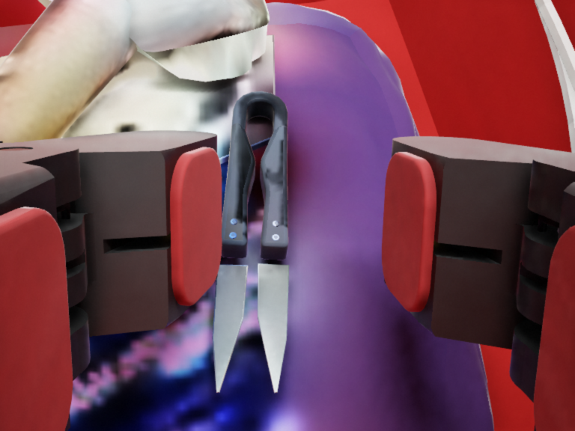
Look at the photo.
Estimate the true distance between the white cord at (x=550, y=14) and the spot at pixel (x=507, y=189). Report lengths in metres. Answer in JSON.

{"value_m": 0.077}

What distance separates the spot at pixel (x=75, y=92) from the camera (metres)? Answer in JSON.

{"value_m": 0.204}

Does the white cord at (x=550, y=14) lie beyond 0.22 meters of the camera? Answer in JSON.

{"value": false}

